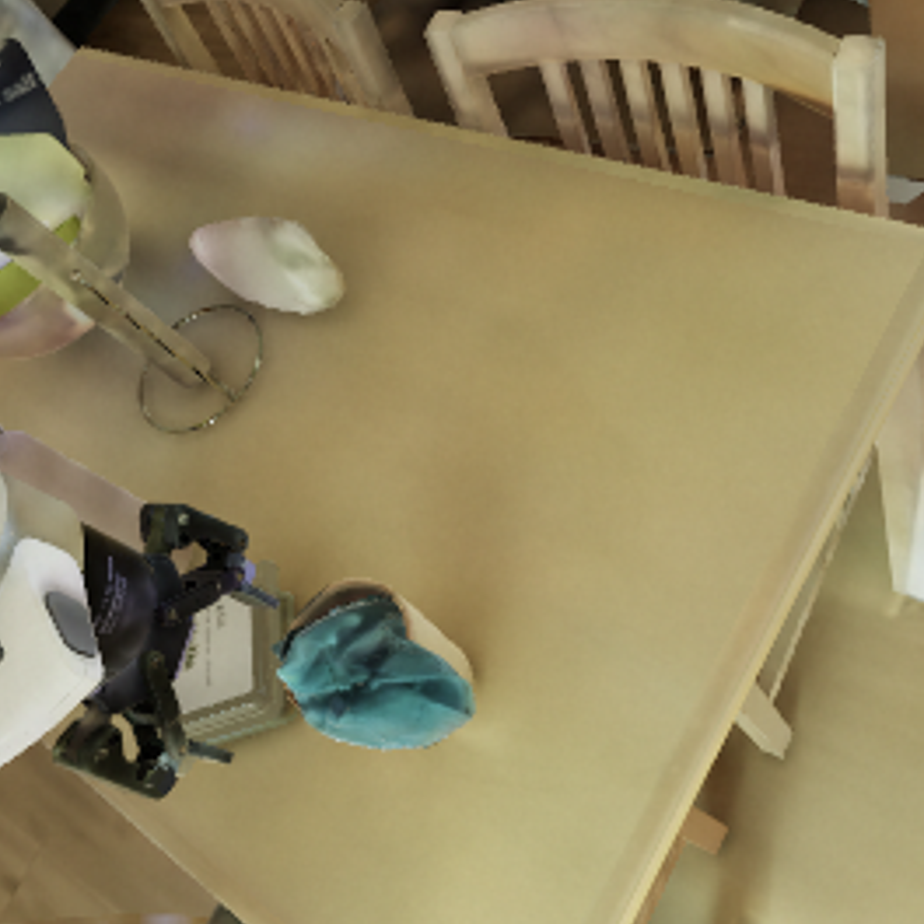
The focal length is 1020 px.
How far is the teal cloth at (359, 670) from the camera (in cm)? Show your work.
Actual size ≈ 11.7 cm
Opposite edges: (312, 621), (429, 745)
Apparent size = sqrt((429 - 312)^2 + (745 - 621)^2) = 170 px
Depth = focal length * actual size / apparent size = 1020 * 11.7 / 170 = 70.2 cm
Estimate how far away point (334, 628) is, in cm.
69.9
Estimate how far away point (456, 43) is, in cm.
104.7
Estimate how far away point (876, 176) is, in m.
0.91
